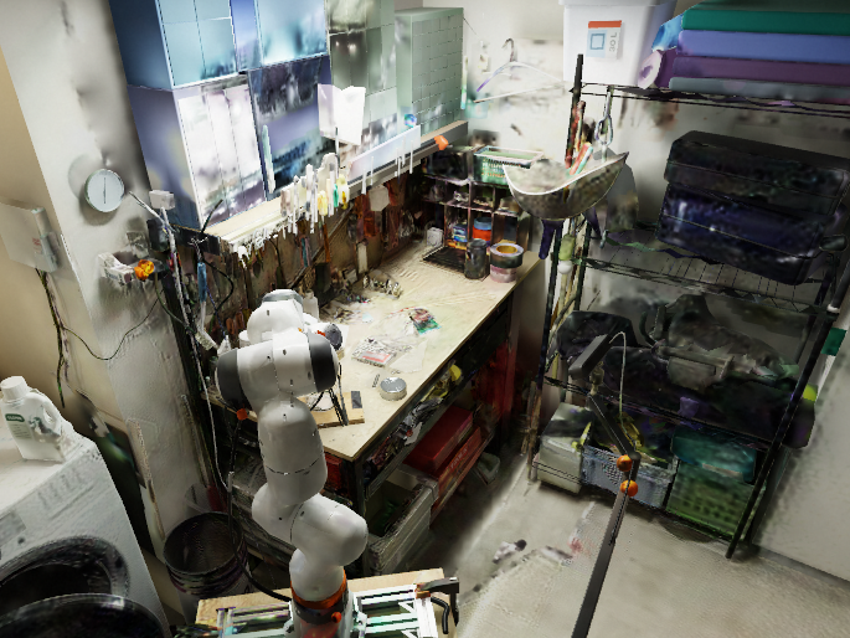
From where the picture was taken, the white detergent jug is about 1.59 meters away.
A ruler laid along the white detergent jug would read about 0.24 meters.
